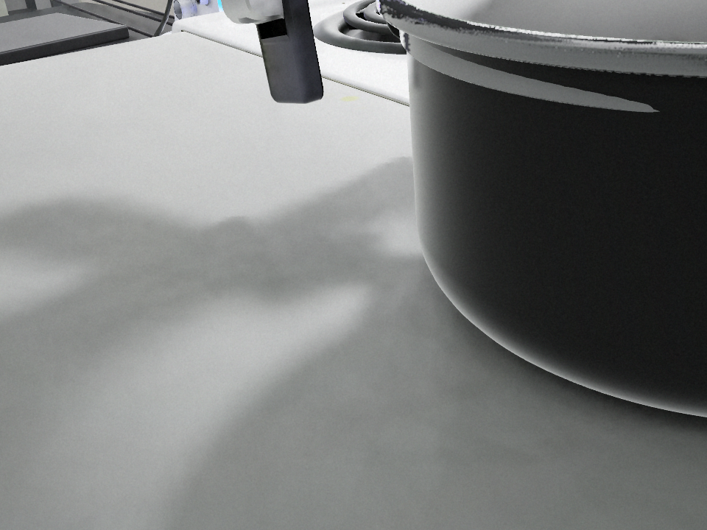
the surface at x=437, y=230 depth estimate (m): 0.171
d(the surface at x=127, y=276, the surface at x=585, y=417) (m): 0.133
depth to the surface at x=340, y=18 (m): 0.550
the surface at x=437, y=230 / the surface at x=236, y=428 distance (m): 0.059
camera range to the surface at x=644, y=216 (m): 0.126
